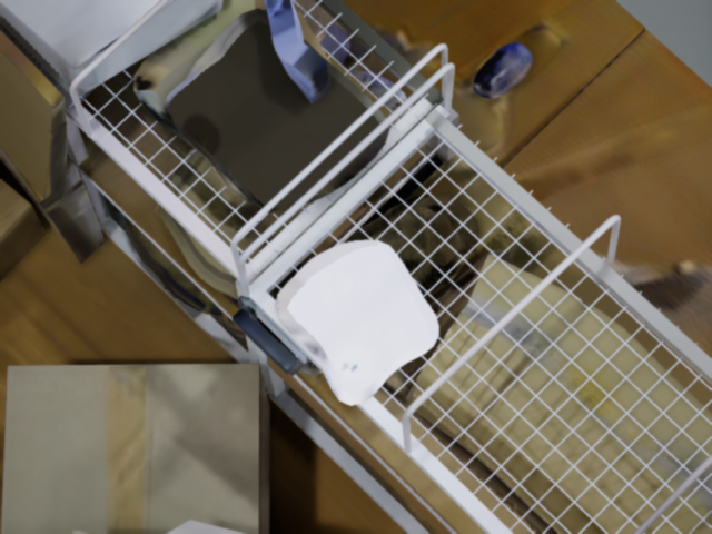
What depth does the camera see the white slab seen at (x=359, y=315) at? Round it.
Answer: Close to 4.4 metres.
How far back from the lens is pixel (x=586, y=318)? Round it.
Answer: Pixel (x=586, y=318) sits about 4.4 metres away.
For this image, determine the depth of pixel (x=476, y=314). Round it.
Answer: Estimated at 4.4 metres.
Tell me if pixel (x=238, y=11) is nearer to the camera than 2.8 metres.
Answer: no
